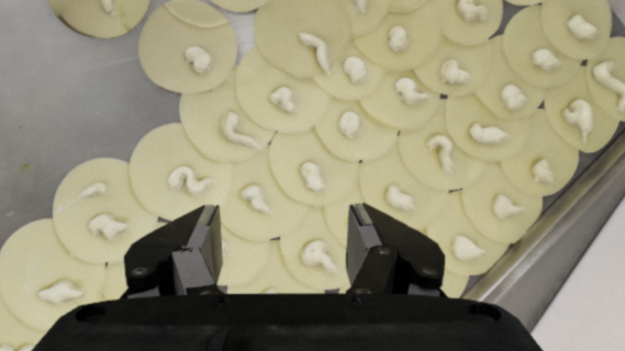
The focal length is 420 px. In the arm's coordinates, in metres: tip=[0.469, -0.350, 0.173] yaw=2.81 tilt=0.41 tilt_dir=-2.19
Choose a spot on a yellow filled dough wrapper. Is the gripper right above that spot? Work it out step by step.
Yellow filled dough wrapper: at (193, 33)
Going straight down, the gripper lands at: (254, 226)
Gap right in the image ≈ -0.056 m
Gap up in the image ≈ 0.172 m
Image right, in the arm's axes = (cos(yaw), sin(yaw)) = (cos(2.81), sin(2.81)) = (-0.946, 0.326)
Image up, in the arm's axes = (-sin(yaw), cos(yaw)) = (-0.326, -0.946)
Move = gap right × image right + gap up × image up = -0.056 × (-0.946, 0.326) + 0.172 × (-0.326, -0.946) = (-0.003, -0.181) m
Target = tip + move = (0.469, -0.350) + (-0.003, -0.181) = (0.466, -0.531) m
Distance to move = √((-0.003)² + (-0.181)²) = 0.181 m
Lined up (within 0.02 m)? 0.181 ≥ 0.02, so no
